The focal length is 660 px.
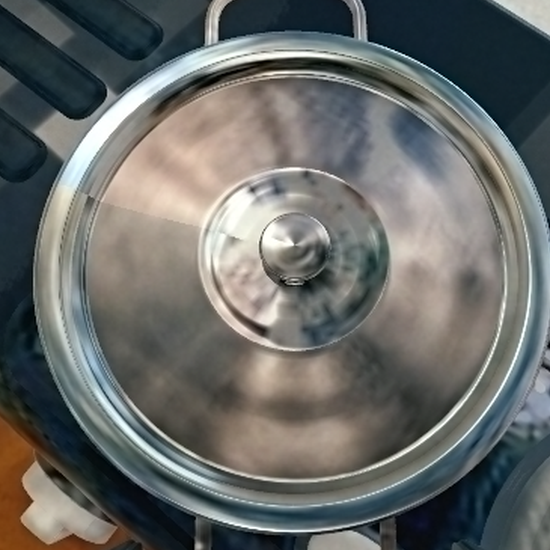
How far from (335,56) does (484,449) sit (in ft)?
0.271

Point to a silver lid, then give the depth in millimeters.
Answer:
(345,308), 122 millimeters

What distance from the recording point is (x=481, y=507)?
15.4 centimetres

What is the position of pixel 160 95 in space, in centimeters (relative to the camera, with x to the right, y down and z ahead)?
(-2.4, -3.7, 13.5)

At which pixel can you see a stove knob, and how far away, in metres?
(59, 516), 0.165 metres

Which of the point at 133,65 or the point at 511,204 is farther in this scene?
the point at 133,65

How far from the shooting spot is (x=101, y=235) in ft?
0.429

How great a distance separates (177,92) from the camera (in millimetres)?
136

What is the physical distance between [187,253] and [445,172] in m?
0.054

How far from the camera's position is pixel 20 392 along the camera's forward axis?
0.528 feet

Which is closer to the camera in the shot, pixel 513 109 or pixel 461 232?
pixel 461 232

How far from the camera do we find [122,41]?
0.184 metres

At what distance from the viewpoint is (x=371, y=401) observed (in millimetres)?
121

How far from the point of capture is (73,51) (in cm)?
18.5

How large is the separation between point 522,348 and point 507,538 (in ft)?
0.176

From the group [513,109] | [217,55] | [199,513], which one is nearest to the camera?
[199,513]

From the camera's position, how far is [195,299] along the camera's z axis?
12.4cm

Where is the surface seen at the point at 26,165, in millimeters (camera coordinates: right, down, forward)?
(-66, -29, 175)

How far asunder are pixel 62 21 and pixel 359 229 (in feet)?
0.385
